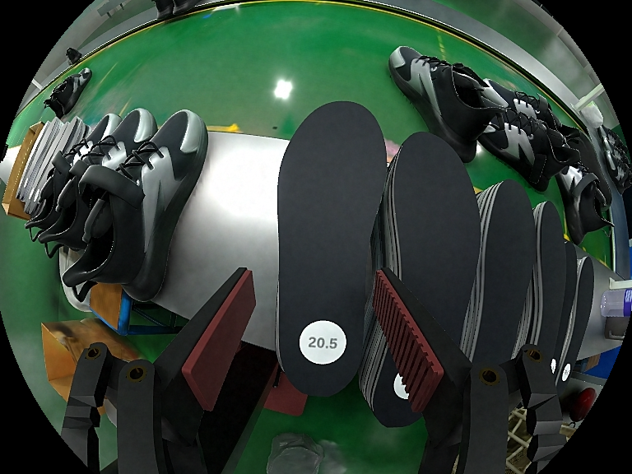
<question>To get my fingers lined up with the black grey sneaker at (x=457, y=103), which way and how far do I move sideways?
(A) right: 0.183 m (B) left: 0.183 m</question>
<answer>A</answer>
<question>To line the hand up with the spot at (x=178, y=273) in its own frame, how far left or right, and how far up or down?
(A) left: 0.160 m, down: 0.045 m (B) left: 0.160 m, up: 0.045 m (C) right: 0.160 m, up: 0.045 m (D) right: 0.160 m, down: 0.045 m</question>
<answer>A</answer>
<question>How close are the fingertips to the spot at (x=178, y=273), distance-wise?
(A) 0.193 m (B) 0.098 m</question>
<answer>A</answer>
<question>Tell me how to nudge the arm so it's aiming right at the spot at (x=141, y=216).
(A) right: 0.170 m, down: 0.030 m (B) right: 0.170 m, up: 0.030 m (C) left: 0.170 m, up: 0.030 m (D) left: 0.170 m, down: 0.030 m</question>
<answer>C</answer>
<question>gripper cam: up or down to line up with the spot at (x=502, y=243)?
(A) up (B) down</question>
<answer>A</answer>
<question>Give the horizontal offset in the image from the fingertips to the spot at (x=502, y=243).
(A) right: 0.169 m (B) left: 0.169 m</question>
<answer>A</answer>
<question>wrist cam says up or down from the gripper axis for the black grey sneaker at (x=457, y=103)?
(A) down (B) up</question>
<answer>B</answer>
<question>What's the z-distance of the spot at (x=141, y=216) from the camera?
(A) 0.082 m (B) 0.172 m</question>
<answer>B</answer>
